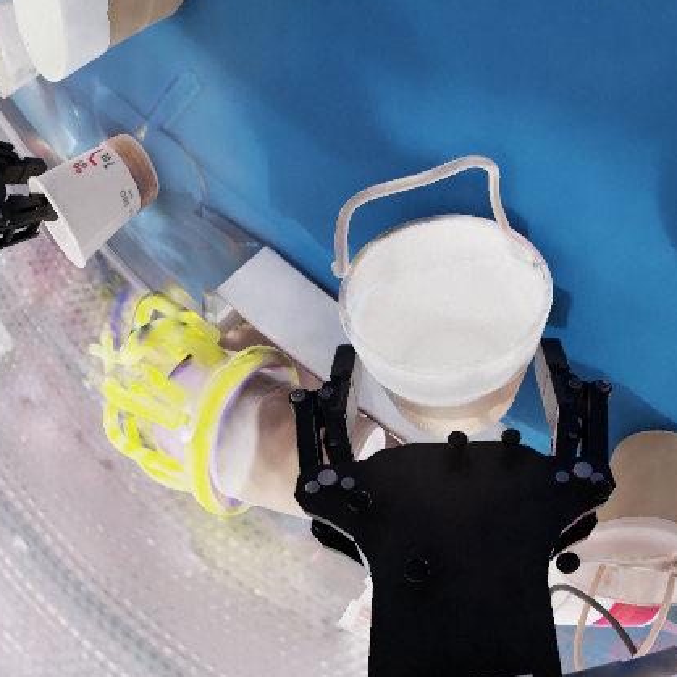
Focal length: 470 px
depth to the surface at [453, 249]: 0.17 m.
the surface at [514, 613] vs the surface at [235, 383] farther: The surface at [235, 383].
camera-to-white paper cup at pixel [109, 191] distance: 0.26 m.
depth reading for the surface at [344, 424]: 0.15 m.
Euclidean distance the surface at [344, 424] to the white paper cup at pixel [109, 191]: 0.22 m.
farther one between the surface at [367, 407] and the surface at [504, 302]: The surface at [367, 407].
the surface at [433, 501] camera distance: 0.12 m.
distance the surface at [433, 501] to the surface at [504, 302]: 0.09 m.
